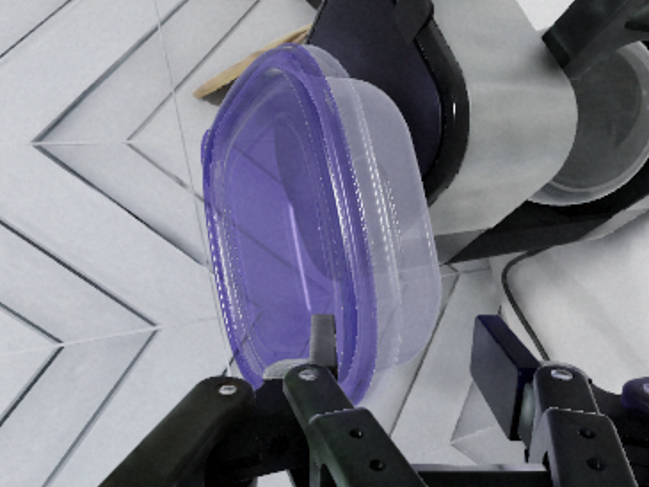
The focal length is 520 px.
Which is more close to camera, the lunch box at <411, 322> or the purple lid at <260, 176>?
The lunch box
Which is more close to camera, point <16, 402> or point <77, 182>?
Point <16, 402>
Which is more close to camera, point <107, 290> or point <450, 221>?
Point <450, 221>
